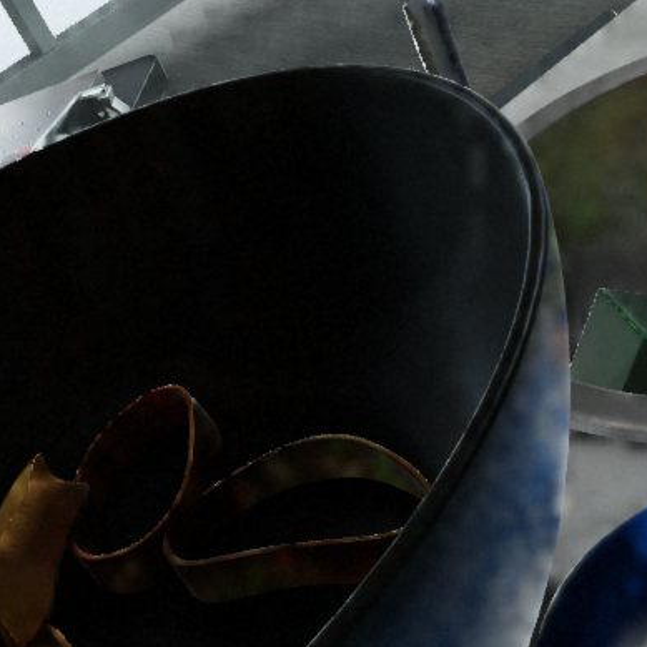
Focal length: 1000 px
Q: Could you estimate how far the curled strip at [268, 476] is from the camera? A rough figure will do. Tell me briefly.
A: Its depth is about 0.18 m.
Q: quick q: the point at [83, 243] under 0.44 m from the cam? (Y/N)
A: Y
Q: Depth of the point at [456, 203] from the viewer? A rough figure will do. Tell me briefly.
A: The camera is 0.16 m from the point at [456, 203].
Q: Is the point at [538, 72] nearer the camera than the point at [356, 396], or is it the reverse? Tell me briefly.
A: The point at [356, 396] is closer to the camera.
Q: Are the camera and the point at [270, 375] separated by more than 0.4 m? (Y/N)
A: N
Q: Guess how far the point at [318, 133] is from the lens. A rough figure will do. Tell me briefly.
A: About 0.18 m from the camera.
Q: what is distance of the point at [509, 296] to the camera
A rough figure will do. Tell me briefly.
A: Looks like 0.15 m.
